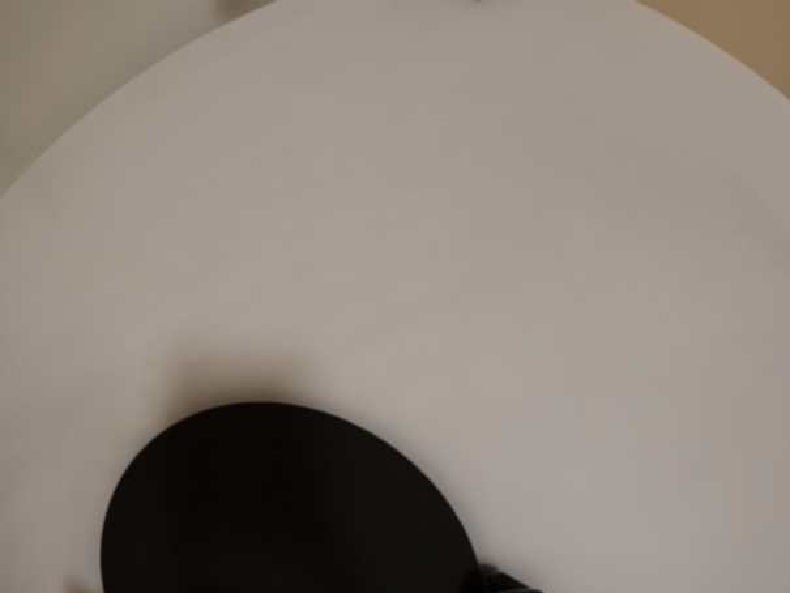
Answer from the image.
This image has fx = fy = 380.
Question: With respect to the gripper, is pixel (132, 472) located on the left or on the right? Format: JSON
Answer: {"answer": "left"}

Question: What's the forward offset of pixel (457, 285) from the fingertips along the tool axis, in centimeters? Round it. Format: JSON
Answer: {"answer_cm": 6}

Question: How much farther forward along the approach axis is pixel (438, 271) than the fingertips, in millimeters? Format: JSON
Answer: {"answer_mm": 68}

